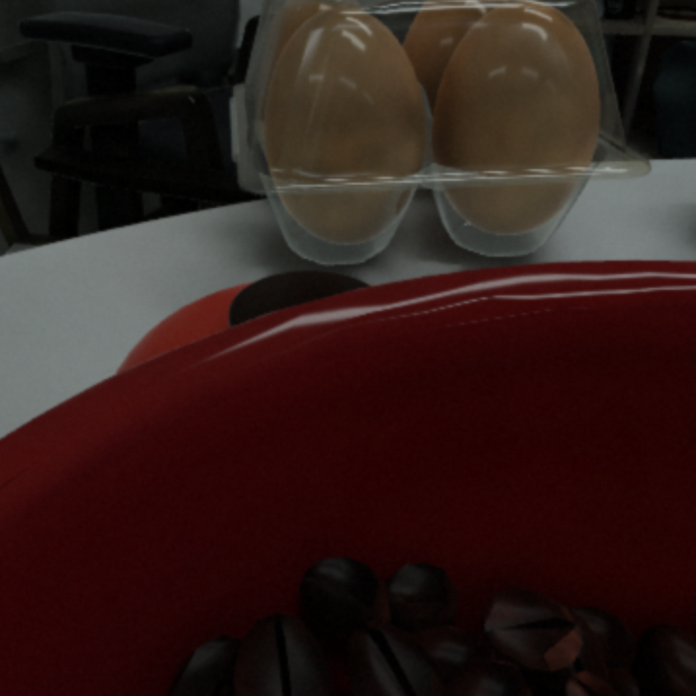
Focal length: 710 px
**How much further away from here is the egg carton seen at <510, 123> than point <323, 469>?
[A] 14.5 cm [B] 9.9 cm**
B

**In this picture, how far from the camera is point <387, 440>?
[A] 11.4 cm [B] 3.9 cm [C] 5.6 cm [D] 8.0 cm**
D

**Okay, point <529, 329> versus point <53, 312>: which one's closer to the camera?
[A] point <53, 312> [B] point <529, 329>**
B

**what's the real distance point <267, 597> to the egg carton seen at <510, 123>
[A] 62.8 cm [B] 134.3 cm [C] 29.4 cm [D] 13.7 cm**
D

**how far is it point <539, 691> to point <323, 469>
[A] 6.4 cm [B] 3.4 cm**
B

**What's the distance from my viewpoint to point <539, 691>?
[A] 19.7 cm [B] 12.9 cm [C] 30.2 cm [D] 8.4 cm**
D

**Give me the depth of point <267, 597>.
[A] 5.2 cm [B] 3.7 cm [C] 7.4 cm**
C

